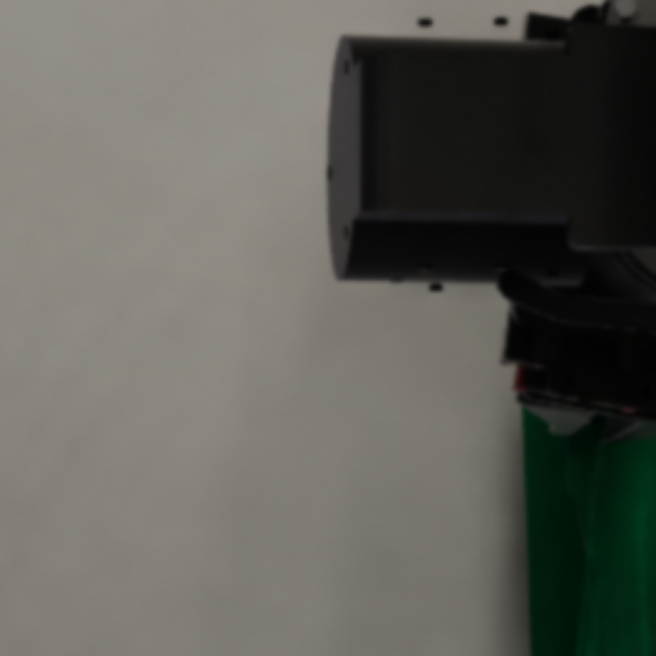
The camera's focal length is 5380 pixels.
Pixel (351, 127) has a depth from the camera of 122 cm.
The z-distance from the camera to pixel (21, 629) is 149 cm.
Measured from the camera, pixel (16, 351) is 150 cm away.
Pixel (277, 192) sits 150 cm from the camera.
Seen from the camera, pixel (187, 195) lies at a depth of 150 cm.
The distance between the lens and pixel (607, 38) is 120 cm.
